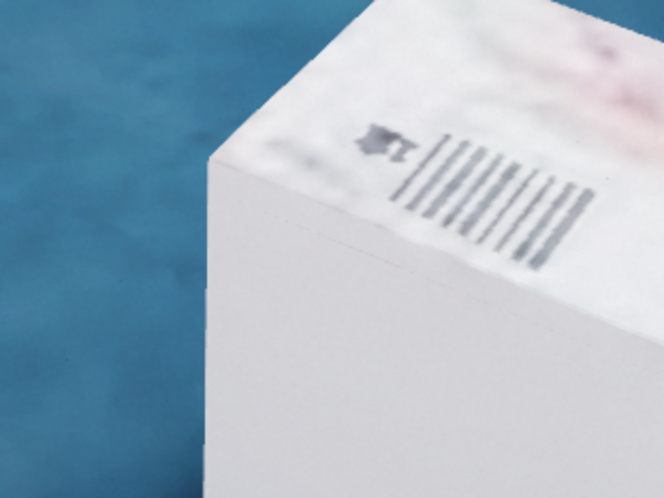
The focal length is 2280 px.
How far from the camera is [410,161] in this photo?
0.769ft

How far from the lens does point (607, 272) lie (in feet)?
0.73

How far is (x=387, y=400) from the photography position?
0.793 ft

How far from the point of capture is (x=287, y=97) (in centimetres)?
24.1

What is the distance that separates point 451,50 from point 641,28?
12.6cm

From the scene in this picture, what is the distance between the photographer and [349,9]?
0.37 meters

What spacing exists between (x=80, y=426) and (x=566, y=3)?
12.1 cm

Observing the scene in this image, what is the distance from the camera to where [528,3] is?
0.26 meters

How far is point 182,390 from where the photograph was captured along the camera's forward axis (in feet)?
0.99

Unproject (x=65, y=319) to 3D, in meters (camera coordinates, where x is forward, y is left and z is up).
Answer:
(0.312, 0.036, -0.010)

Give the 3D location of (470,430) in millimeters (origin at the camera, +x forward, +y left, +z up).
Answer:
(238, -14, -19)

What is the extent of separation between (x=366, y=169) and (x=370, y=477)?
1.48 inches

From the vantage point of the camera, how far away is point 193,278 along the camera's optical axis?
31.9 cm

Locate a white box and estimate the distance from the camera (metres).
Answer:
(543, 227), 0.228 metres
